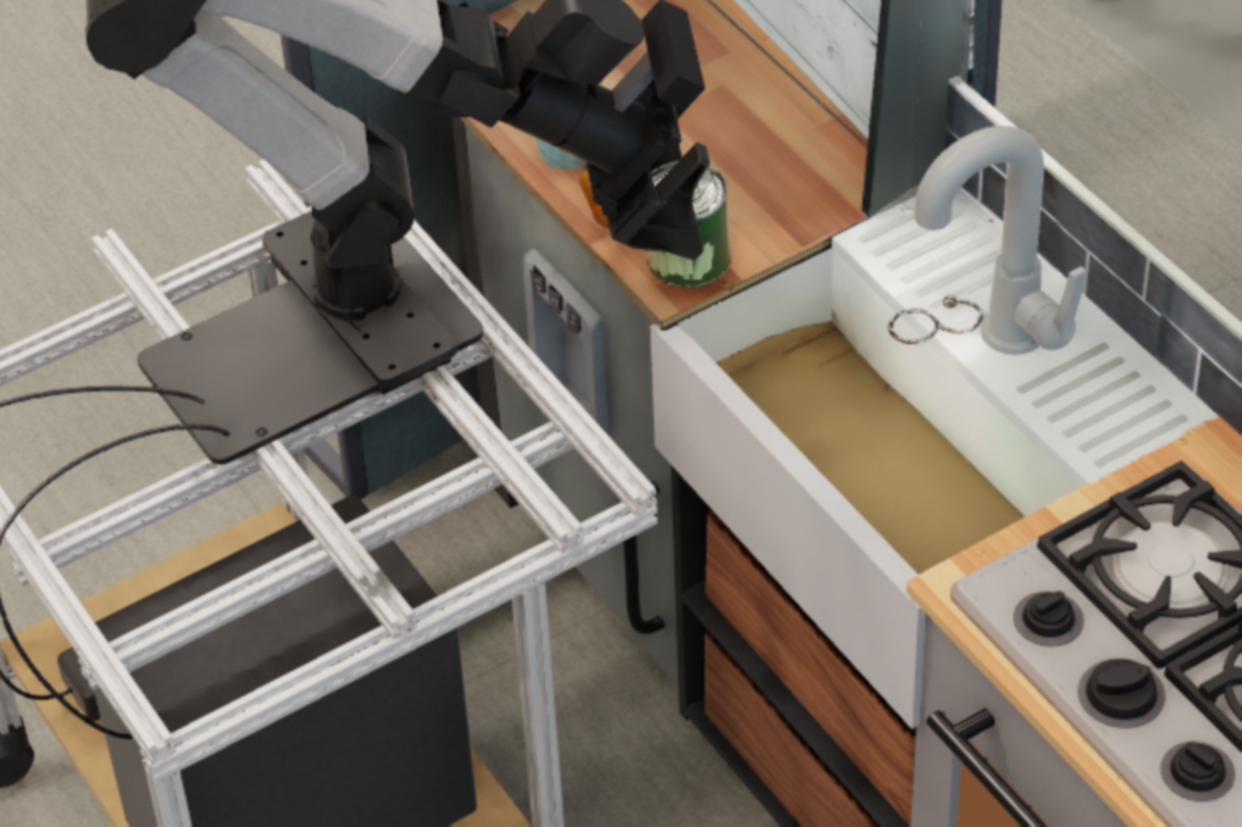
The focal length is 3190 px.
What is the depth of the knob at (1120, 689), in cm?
214.2
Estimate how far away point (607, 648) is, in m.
2.939
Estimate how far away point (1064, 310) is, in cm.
235.6
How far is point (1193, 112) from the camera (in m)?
3.374
